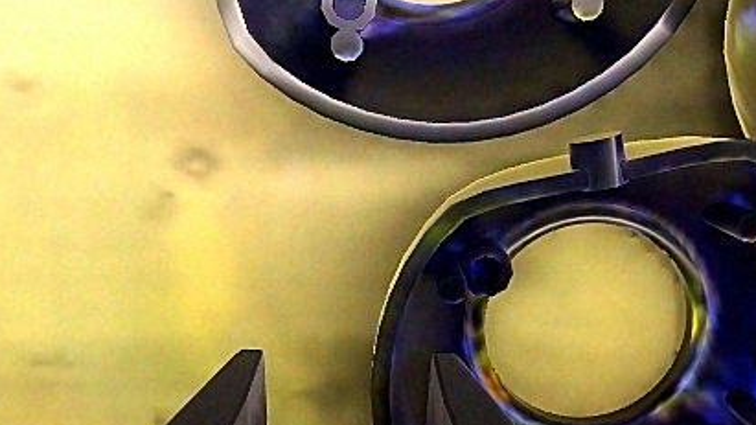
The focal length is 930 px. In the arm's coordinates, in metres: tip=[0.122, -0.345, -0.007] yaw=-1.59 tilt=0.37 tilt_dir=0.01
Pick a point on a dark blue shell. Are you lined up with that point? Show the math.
Dark blue shell: pixel (569, 15)
Going straight down, the gripper lands at: (352, 327)
Error right in the image ≈ 0.026 m
Error up in the image ≈ 0.048 m
Image right, in the arm's axes = (cos(yaw), sin(yaw)) = (cos(-1.59), sin(-1.59)) = (-0.019, -1.000)
Image up, in the arm's axes = (-sin(yaw), cos(yaw)) = (1.000, -0.019)
Move = error right × image right + error up × image up = 0.026 × (-0.019, -1.000) + 0.048 × (1.000, -0.019) = (0.048, -0.027) m
Goal = tip + move = (0.122, -0.345) + (0.048, -0.027) = (0.170, -0.372) m
Distance to move = √(0.048² + (-0.027)²) = 0.055 m
Lined up (within 0.02 m)? 0.055 ≥ 0.02, so no
